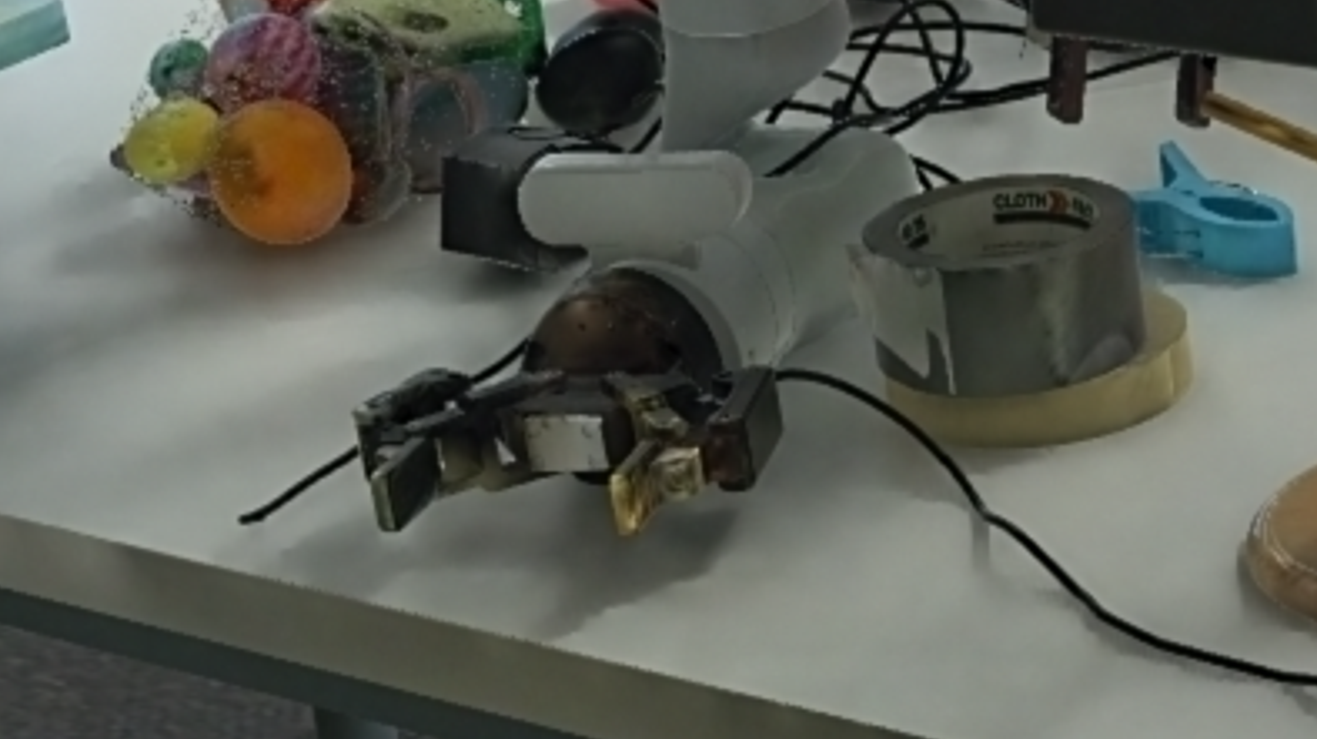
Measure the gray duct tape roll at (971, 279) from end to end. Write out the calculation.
Actual size ≈ 10.7 cm
Opposite edges: (854, 307), (1139, 266)
Apparent size = √((1139 − 854)² + (307 − 266)²) = 288 px
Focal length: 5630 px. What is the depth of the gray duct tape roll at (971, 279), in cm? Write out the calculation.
Depth = focal length × actual size / apparent size = 5630 × 10.7 / 288 = 209.2 cm
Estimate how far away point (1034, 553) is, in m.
1.952
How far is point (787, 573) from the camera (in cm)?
199.2
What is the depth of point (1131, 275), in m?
2.083
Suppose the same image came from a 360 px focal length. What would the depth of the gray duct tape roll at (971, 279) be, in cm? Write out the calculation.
Depth = focal length × actual size / apparent size = 360 × 10.7 / 288 = 13.4 cm
